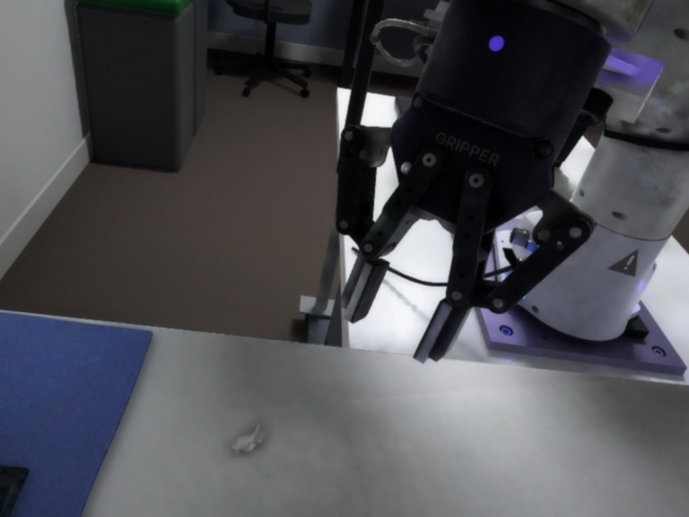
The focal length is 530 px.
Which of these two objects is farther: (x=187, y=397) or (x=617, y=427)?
(x=617, y=427)

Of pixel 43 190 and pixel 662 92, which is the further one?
pixel 43 190

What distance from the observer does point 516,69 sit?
0.740ft

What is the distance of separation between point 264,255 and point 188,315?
1.360ft

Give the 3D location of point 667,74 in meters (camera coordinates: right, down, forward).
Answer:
(0.267, -0.153, 0.465)

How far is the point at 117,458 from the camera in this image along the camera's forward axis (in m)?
0.311

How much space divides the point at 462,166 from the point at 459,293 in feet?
0.205

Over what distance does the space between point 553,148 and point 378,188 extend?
689 mm

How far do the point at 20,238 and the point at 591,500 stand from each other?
186.2 centimetres

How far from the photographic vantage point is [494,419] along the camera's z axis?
390 mm

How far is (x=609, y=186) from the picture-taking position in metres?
0.593

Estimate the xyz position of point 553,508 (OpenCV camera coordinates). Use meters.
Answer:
(0.129, 0.156, 0.343)

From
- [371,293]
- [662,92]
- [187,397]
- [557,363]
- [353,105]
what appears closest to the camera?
[371,293]

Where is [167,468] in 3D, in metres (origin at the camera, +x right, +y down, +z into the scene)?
(-0.106, 0.126, 0.312)

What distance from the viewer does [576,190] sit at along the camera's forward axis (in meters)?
0.646

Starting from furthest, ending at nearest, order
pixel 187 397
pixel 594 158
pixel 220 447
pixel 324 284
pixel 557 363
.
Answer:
1. pixel 324 284
2. pixel 557 363
3. pixel 594 158
4. pixel 187 397
5. pixel 220 447

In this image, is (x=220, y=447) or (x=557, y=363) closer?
(x=220, y=447)

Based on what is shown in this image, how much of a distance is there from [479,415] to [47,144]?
1970 mm

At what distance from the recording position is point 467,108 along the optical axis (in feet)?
0.772

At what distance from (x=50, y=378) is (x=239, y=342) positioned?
0.433 ft

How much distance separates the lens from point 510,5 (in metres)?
0.222

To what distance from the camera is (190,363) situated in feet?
1.240

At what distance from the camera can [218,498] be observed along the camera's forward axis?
0.304m
